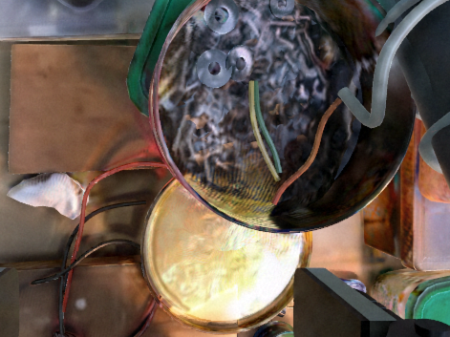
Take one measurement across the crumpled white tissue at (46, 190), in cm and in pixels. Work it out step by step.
Physical size: about 2.7 cm
Edge pixels: (42, 206), (53, 172)
Size in pixels = sqrt((53 - 42)^2 + (206 - 172)^2) = 36 px
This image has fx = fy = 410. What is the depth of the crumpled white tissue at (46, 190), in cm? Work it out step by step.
Distance = focal length * physical size / size in pixels = 410 * 2.7 / 36 = 30.8 cm
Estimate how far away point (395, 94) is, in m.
0.24
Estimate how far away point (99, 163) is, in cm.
32.5
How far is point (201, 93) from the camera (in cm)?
22.9
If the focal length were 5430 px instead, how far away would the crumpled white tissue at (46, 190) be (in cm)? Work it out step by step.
Distance = focal length * physical size / size in pixels = 5430 * 2.7 / 36 = 407.3 cm
